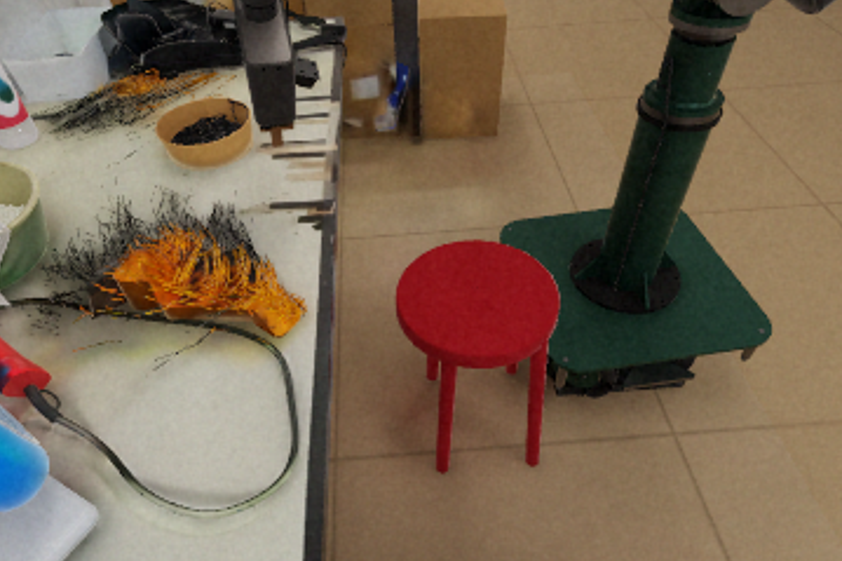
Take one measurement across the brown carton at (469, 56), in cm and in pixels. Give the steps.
Real span ≈ 30.0 cm
Endpoints: (420, 56), (504, 56)
Span in pixels = 504 - 420 = 84 px
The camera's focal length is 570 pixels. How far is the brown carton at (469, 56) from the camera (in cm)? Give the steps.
Distance = focal length × real span / span in pixels = 570 × 30.0 / 84 = 203.6 cm
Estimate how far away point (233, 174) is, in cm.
84.6
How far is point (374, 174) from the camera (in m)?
2.123
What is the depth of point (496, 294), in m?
1.065
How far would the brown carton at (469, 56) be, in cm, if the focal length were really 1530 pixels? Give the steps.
Distance = focal length × real span / span in pixels = 1530 × 30.0 / 84 = 546.4 cm
